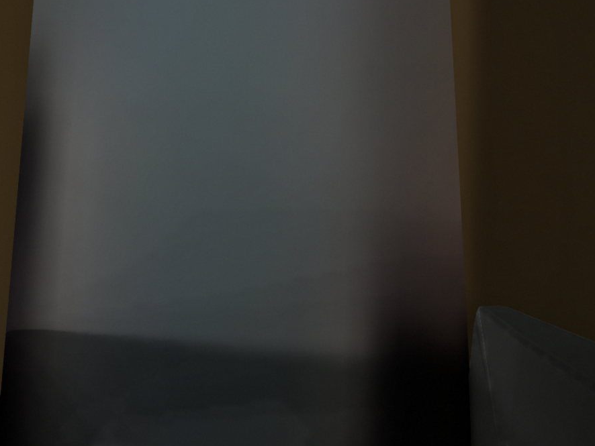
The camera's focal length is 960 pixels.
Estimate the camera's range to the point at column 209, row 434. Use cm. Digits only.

9.2

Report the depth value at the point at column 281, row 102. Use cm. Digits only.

9.8

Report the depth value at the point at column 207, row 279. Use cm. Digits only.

9.5

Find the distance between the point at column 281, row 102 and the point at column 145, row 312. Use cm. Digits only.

2.5

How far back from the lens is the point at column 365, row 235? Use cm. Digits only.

9.5

